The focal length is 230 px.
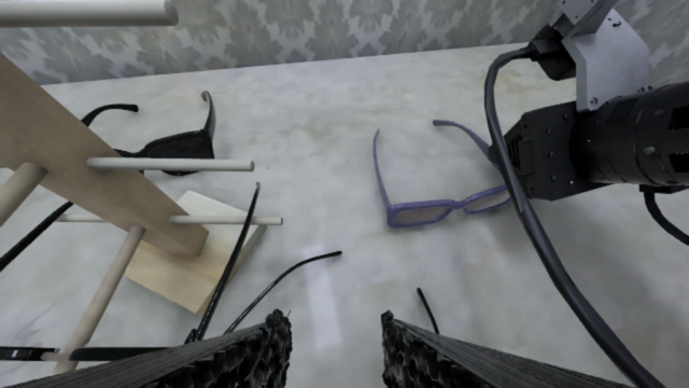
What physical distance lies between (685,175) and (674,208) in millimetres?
229

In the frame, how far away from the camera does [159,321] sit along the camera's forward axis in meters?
0.19

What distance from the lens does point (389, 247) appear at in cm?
23.0

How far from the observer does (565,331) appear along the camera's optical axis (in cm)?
19.1

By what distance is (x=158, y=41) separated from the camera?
38.1 centimetres

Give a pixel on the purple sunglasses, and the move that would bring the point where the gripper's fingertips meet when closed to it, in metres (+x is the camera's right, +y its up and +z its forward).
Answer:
(420, 211), offset (0.074, 0.033, 0.137)

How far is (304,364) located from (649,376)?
0.589 ft

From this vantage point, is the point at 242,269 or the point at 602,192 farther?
the point at 602,192

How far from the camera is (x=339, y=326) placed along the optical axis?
193 mm

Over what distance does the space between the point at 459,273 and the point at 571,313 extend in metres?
0.09

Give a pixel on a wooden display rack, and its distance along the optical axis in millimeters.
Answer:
(163,257), 206 millimeters

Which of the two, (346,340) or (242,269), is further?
(242,269)

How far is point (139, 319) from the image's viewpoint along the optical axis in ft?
0.64

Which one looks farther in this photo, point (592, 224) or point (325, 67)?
point (325, 67)

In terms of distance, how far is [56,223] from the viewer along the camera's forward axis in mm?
244

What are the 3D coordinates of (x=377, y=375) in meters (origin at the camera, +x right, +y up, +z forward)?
(0.024, -0.135, 0.175)

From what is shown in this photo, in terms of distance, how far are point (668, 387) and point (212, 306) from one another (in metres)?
0.32

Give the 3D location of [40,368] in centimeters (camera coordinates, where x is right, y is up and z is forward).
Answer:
(-22.9, -13.1, 17.7)

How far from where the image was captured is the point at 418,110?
1.142ft
